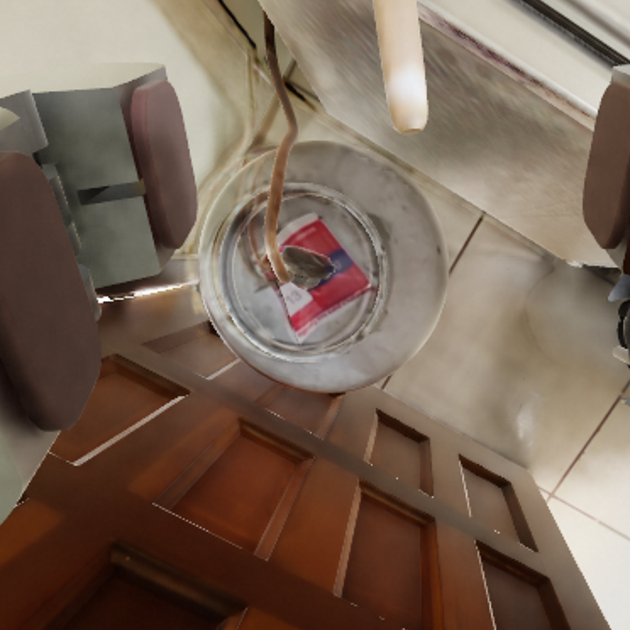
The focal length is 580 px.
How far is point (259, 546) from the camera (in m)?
0.51
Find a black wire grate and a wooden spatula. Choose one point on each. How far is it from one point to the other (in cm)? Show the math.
Black wire grate: pixel (532, 0), depth ≈ 30.8 cm
Wooden spatula: pixel (390, 38), depth ≈ 26.5 cm
Difference across the image ≈ 8.9 cm
Depth difference = 30.8 - 26.5 = 4.3 cm
Total distance = √(difference across the image² + depth difference²) = √(8.9² + 4.3²) = 9.9 cm
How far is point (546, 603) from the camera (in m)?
0.71
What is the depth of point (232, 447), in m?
0.66
